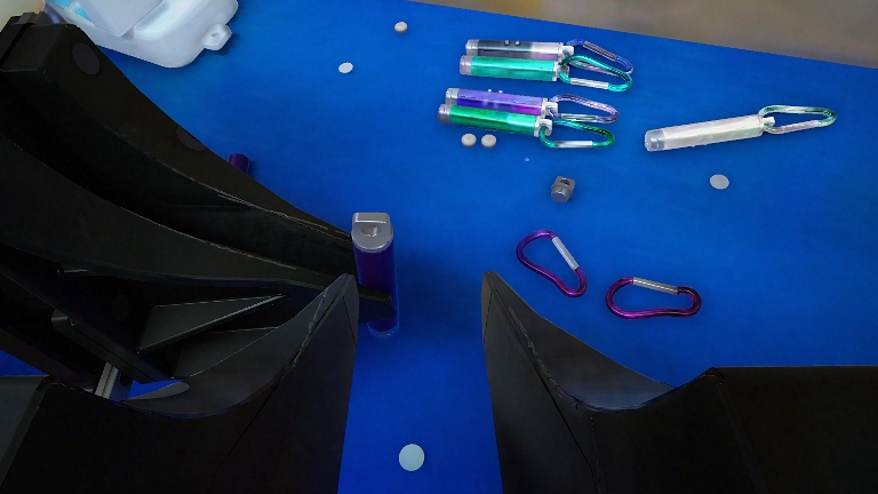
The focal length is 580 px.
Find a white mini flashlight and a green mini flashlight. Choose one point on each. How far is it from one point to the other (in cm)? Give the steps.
White mini flashlight: at (716, 135), depth ≈ 33.6 cm
Green mini flashlight: at (518, 124), depth ≈ 35.6 cm
Gap in the image plane ≈ 11.2 cm
Depth gap = 35.6 − 33.6 = 2.0 cm
Distance = √(gap in the image plane² + depth gap²) = √(11.2² + 2.0²) = 11.4 cm
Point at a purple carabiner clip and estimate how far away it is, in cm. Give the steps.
Position in the image: (566, 289)
Opposite edges: (526, 236), (584, 294)
Apparent size = √((584 − 526)² + (294 − 236)²) = 82 px
Physical size ≈ 4.5 cm
Depth = focal length × physical size ÷ apparent size = 580 × 4.5 ÷ 82 = 31.8 cm
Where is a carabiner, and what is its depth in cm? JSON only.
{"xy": [772, 128], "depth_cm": 33.6}
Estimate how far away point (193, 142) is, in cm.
17.5
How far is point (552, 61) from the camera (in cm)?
37.8
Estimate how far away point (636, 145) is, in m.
0.35
